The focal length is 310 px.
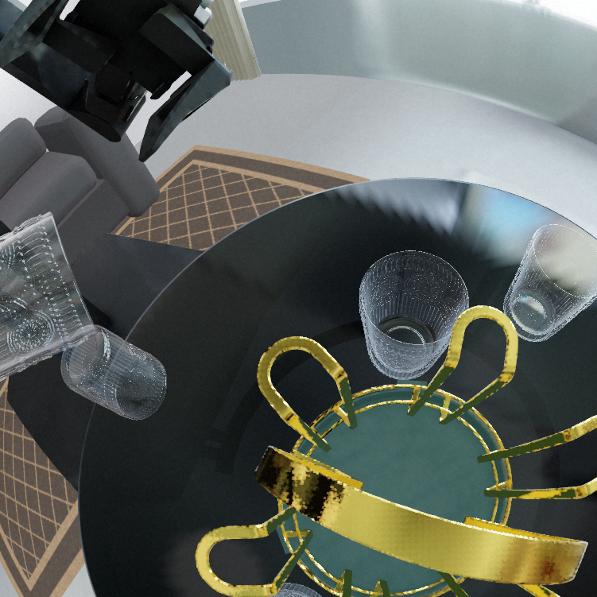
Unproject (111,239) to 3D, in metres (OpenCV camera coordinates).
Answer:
(-0.557, -0.175, 0.813)

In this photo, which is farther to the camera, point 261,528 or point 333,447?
point 333,447

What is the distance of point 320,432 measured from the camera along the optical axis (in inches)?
10.09

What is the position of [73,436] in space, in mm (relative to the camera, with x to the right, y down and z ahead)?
(-479, 294, 504)

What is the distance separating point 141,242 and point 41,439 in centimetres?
57.6

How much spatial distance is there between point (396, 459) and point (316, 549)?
0.341 feet

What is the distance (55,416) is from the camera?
53.8cm

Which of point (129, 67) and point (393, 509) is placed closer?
point (393, 509)

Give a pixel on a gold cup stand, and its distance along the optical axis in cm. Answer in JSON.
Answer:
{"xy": [363, 493], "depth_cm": 5.2}

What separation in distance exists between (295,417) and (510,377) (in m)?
0.090

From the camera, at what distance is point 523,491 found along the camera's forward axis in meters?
0.117

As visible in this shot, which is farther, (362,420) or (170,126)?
(362,420)

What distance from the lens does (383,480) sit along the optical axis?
0.225m

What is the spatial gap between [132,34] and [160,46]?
1.38 inches

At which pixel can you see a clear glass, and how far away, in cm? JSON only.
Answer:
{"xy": [562, 291], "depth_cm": 17.8}

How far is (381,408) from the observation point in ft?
0.849

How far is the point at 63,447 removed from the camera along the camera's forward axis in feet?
1.622

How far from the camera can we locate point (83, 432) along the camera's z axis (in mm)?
506

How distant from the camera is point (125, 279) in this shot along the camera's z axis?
2.310 feet
